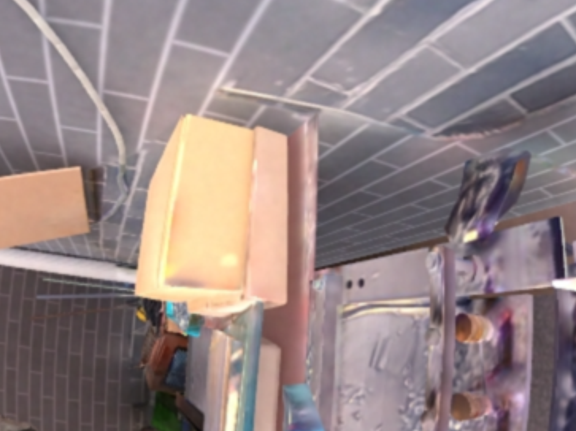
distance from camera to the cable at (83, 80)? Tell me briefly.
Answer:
It's about 361 millimeters away.
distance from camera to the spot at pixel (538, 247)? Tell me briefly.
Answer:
It's about 186 millimeters away.
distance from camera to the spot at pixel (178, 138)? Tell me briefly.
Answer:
It's about 417 millimeters away.
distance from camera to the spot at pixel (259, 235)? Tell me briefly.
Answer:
It's about 405 millimeters away.
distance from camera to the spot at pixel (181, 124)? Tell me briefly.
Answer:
It's about 417 millimeters away.
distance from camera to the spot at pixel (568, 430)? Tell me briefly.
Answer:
It's about 153 millimeters away.
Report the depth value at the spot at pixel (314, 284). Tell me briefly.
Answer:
350 millimeters from the camera.
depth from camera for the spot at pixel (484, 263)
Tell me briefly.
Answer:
Roughly 219 millimeters from the viewpoint.
